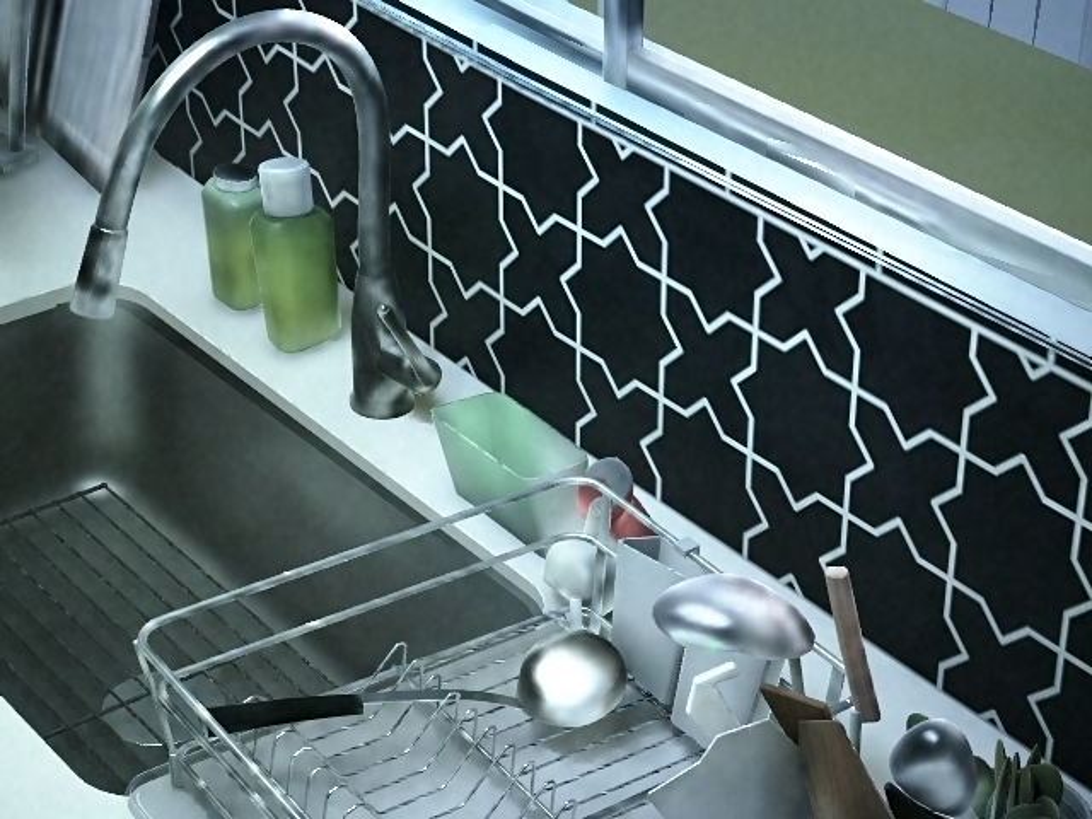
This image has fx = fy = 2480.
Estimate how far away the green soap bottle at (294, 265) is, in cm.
236.8
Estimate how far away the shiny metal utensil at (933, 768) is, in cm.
137.5
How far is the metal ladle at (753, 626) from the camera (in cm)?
139.0
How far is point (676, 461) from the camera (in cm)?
200.3
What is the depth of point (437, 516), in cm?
203.4
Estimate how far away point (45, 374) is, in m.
2.403
